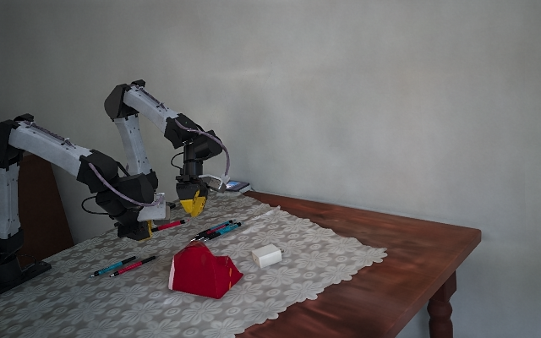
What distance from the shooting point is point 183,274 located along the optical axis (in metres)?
1.131

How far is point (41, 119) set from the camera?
267.0 cm

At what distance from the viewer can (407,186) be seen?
1327mm

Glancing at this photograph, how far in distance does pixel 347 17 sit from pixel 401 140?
35.3 cm

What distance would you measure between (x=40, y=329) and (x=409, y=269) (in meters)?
0.811

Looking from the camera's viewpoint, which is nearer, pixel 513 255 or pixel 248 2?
pixel 513 255

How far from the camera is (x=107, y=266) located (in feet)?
4.222

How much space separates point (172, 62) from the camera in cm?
182.1

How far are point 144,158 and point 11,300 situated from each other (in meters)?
0.554

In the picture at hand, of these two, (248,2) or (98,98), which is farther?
(98,98)

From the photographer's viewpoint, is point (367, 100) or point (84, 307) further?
point (367, 100)

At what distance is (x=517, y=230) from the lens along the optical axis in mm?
1173

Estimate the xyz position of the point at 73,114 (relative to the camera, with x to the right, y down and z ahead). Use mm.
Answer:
(-973, -270, 2431)

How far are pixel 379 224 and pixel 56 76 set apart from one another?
184.9 centimetres

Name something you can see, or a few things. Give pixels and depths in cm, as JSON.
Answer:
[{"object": "white wall charger", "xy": [264, 256], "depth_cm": 117.2}, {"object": "red packet", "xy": [203, 281], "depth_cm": 109.8}]

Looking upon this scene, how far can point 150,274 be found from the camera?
1.235 meters

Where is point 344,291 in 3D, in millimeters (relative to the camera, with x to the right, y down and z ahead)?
(154, 257, 1025)

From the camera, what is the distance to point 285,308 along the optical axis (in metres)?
0.994
